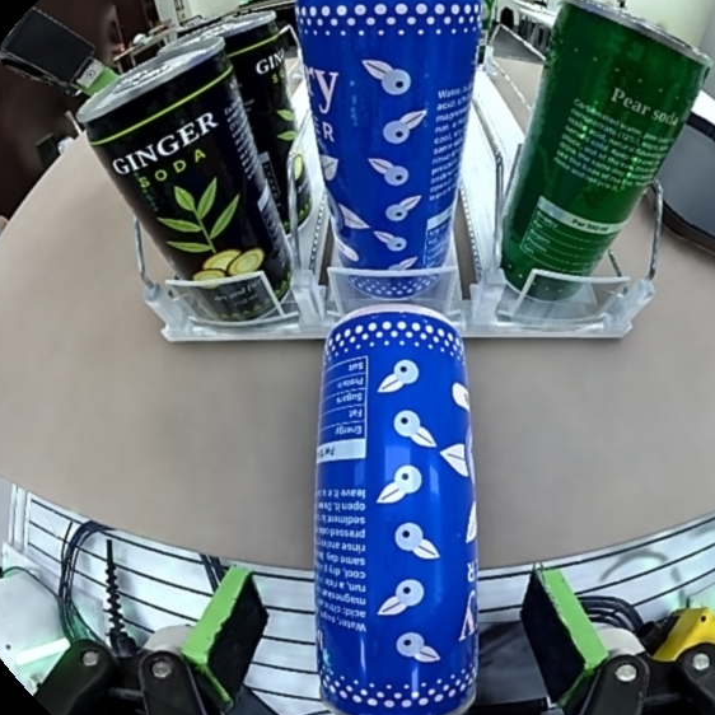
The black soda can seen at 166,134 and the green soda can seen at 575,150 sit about 12.0 cm from each other.
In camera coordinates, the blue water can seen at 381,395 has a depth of 9.7 cm.
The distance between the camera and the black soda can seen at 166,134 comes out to 7.1 cm.
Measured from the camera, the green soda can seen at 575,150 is 7.9 cm away.
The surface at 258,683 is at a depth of 19.8 cm.
